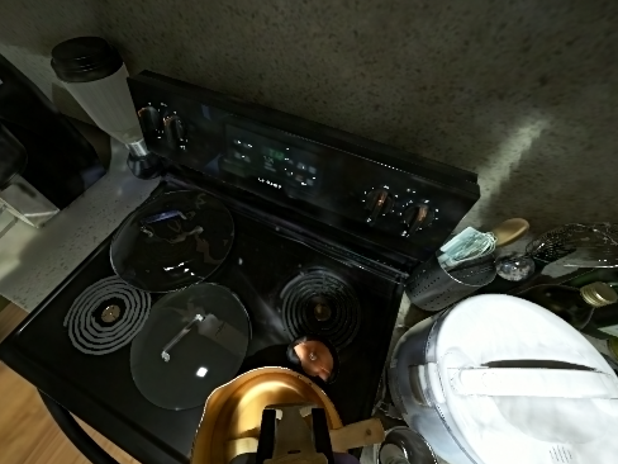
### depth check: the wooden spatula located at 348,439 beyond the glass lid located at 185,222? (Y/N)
N

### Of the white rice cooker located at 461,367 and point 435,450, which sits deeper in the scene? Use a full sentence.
Seen from the camera, of the white rice cooker located at 461,367 and point 435,450 the further one is point 435,450.

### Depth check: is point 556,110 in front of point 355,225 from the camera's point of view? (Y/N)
Y

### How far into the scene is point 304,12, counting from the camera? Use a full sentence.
Seen from the camera, point 304,12 lies at a depth of 42.0 centimetres.

